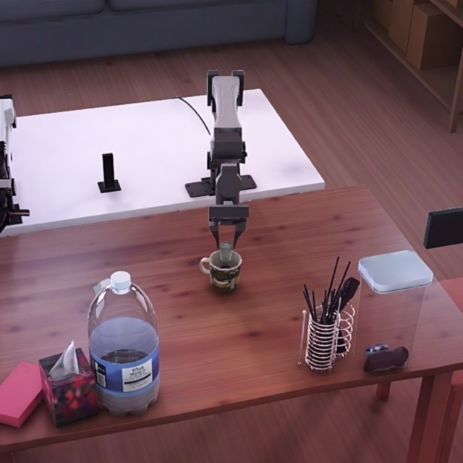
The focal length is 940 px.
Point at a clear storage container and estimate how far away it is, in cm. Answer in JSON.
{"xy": [388, 323], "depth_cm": 201.6}
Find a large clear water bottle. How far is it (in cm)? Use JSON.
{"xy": [133, 386], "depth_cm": 194.0}
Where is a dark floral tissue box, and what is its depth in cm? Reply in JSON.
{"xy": [75, 396], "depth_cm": 193.8}
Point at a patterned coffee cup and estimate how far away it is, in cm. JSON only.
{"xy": [231, 280], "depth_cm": 231.3}
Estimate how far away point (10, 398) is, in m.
1.99
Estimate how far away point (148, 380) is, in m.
1.96
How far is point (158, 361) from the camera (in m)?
1.97
